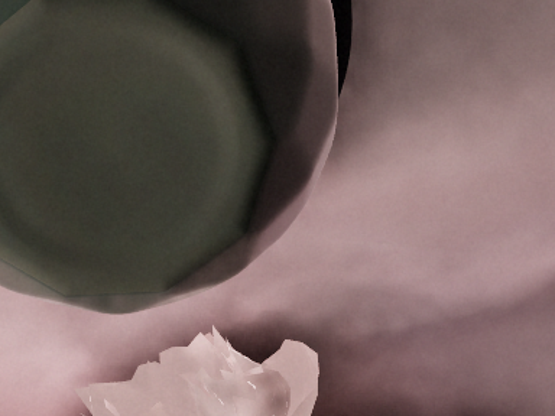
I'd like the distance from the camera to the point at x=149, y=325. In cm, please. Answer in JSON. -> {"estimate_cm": 29.5}
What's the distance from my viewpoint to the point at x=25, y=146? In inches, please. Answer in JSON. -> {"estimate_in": 8.0}
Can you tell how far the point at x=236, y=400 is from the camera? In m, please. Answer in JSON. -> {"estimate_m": 0.264}
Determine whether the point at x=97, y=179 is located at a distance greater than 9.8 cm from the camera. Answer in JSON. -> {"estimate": true}
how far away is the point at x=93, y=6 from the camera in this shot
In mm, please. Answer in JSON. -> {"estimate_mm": 196}
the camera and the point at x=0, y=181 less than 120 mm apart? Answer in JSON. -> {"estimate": false}
